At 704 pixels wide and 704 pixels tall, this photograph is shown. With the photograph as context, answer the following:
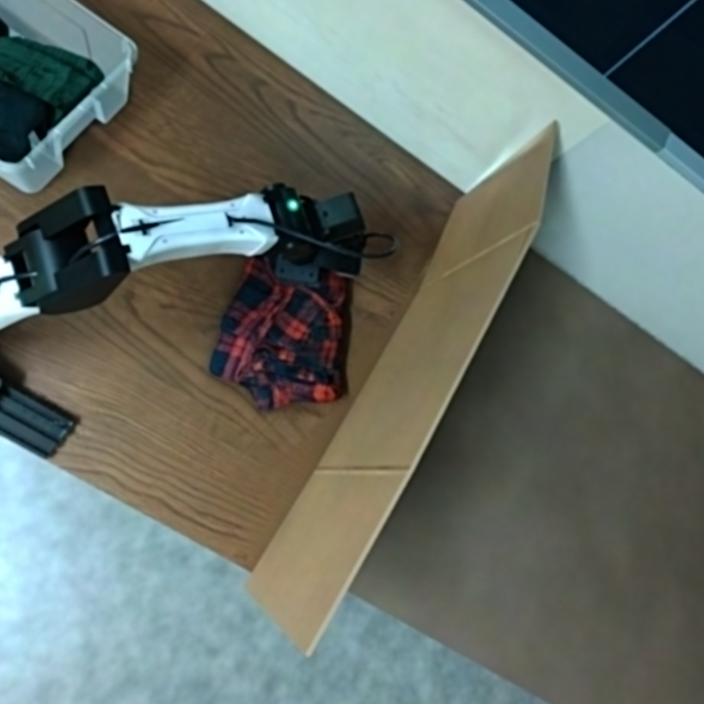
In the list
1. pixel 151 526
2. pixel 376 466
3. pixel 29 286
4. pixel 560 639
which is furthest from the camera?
pixel 151 526

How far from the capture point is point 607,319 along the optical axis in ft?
3.974

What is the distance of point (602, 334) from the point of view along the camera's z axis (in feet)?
3.941

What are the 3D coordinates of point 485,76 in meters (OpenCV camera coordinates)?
(0.214, -0.443, 0.855)

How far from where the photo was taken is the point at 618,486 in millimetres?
1159

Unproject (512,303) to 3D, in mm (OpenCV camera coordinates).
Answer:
(332, -103, 1145)

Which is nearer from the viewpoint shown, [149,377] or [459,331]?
[459,331]

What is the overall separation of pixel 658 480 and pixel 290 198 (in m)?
0.987

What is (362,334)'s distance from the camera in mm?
1042

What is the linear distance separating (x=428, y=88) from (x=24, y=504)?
1375 mm

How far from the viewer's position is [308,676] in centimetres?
165.9

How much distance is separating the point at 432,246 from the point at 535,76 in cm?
38.4

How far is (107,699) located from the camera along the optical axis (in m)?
1.520

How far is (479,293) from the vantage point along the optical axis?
2.641ft

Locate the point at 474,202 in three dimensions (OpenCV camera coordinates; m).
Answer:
(0.229, -0.282, 1.027)

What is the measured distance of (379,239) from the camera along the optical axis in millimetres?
1077

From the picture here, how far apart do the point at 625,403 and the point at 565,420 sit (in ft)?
0.530

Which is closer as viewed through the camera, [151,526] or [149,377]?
[149,377]

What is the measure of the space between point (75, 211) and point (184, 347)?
416 millimetres

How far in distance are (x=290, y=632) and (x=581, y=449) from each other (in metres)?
0.722

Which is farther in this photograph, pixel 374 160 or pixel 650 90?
pixel 374 160

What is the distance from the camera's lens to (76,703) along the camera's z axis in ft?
4.925

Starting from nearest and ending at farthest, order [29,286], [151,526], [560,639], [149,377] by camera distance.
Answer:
[29,286] → [149,377] → [560,639] → [151,526]
